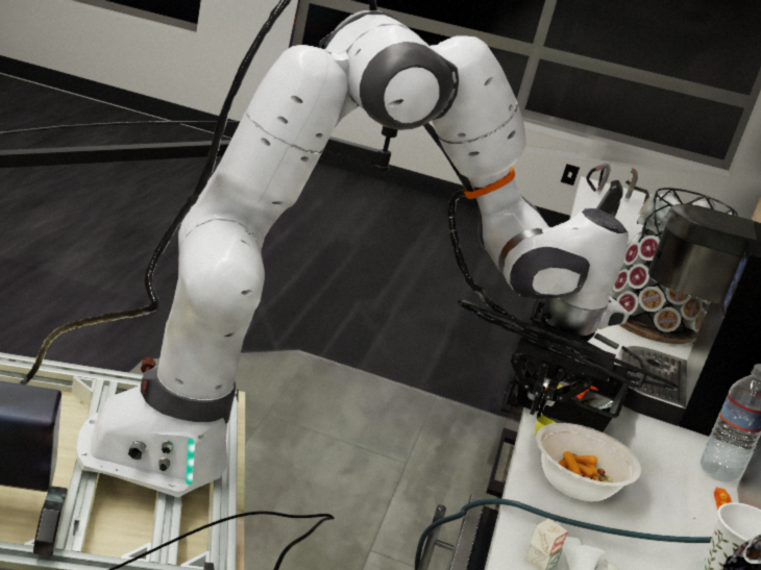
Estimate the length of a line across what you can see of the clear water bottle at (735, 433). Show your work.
Real span ~ 17.9 cm
Opposite edges: (716, 479), (760, 377)
Apparent span = sqrt((760 - 716)**2 + (479 - 377)**2) = 111 px
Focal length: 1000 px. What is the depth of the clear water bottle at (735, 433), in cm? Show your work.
Distance from the camera = focal length * real span / apparent span = 1000 * 17.9 / 111 = 161.3 cm
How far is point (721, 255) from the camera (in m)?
1.669
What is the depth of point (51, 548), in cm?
124.9
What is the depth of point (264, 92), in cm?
122.0
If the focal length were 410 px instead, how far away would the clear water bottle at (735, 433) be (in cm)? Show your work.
Distance from the camera = focal length * real span / apparent span = 410 * 17.9 / 111 = 66.1 cm
